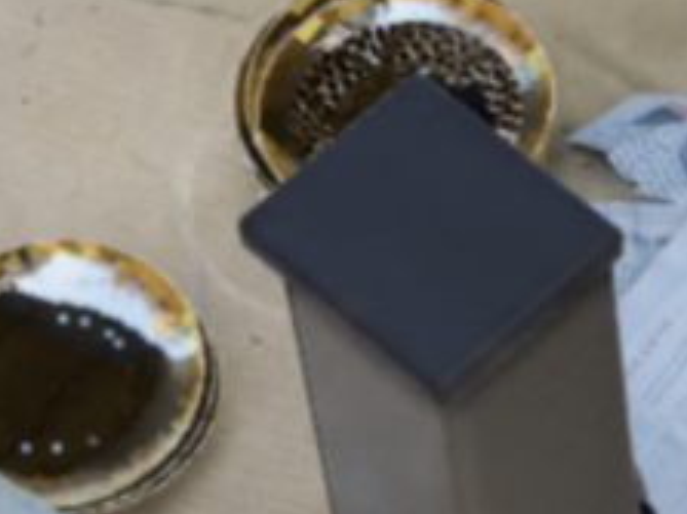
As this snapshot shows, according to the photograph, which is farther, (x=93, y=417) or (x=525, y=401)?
(x=93, y=417)

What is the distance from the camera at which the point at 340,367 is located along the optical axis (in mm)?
2260

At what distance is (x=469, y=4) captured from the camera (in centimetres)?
369.2

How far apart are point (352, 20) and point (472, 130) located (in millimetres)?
1464

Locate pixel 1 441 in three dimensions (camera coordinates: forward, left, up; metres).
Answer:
(3.607, 0.234, -0.127)

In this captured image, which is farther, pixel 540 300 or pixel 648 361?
pixel 648 361

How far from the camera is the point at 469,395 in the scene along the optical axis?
220.1 cm

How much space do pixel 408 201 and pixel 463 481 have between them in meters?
0.123

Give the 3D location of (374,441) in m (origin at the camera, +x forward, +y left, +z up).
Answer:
(2.289, -0.013, -0.080)

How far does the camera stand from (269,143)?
3.645 metres

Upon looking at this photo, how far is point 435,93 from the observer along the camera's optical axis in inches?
88.83

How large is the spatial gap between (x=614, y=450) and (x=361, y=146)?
0.643 feet

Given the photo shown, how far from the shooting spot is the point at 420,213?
222.2 cm

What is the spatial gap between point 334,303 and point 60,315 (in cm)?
146.1

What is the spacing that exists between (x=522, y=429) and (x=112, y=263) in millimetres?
1418

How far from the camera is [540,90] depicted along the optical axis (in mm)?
3645

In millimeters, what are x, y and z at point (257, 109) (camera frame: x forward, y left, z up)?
(3656, 60, 103)

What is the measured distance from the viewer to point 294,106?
367.2 centimetres

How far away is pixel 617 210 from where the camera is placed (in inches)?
143.77

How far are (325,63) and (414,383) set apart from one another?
1.515m

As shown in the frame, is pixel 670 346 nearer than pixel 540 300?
No
